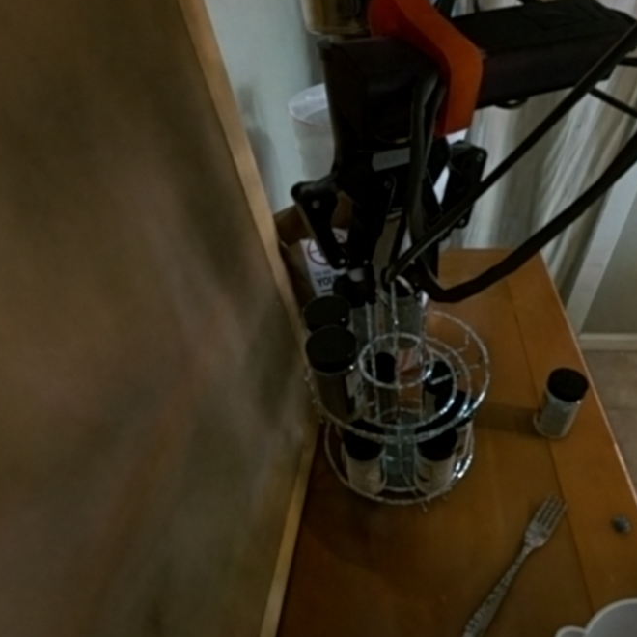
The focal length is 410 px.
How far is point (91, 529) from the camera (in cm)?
19.0
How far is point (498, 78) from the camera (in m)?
0.17
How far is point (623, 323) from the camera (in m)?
1.75
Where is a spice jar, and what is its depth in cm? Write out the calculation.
Pixel: (328, 371)
Opposite edges: (313, 378), (360, 371)
Size in pixels = √((360 − 313)² + (378 − 371)²) = 48 px
Physical size ≈ 4.1 cm
Distance from the camera = focal length × physical size ÷ size in pixels = 410 × 4.1 ÷ 48 = 35.0 cm
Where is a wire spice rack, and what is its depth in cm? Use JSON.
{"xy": [401, 477], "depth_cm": 49.8}
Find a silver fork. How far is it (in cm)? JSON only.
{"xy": [535, 532], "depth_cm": 45.0}
